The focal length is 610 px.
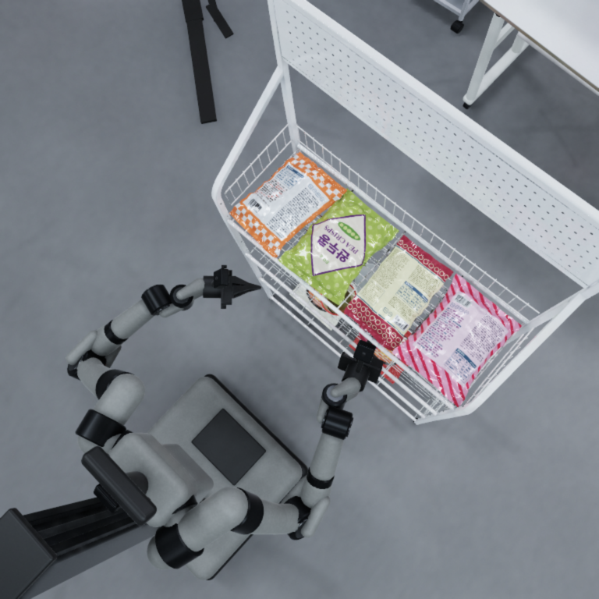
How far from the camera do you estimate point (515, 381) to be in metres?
2.133

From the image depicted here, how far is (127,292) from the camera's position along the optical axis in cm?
232.0

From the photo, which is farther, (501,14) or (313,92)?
(313,92)

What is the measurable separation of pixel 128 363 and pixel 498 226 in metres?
1.459

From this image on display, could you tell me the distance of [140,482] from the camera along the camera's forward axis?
1.253 m

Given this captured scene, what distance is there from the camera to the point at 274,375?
2.206 metres

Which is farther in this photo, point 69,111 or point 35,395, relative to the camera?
point 69,111

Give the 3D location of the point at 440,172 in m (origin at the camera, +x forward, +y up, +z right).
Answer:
(1.035, 0.215, 0.238)

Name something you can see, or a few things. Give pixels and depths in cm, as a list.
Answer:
- white wire rack [511, 156]: 85.5 cm
- pink snack bag [471, 338]: 126.5 cm
- green snack bag [321, 267]: 136.0 cm

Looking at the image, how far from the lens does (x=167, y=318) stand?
2.284 metres

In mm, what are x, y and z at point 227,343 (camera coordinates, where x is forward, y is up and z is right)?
(2245, -162, -265)

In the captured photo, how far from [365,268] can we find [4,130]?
179.6 cm

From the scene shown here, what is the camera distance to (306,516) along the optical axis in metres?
1.452

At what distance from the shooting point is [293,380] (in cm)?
219.6

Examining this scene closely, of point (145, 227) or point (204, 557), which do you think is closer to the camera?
point (204, 557)

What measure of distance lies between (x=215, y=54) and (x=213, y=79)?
0.110m

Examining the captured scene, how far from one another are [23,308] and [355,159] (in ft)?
4.578

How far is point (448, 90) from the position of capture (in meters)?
2.391
